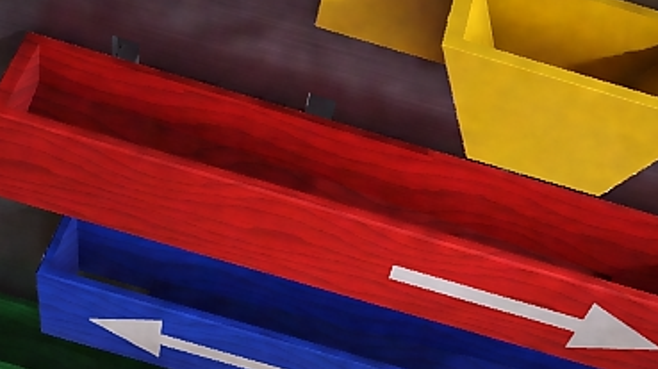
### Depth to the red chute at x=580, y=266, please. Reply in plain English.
31 centimeters.

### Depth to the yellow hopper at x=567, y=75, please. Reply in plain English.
23 centimeters.

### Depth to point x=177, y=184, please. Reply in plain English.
28 centimeters.

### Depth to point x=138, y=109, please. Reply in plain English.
30 centimeters.

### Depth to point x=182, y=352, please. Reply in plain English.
34 centimeters.

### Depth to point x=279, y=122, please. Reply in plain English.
29 centimeters.

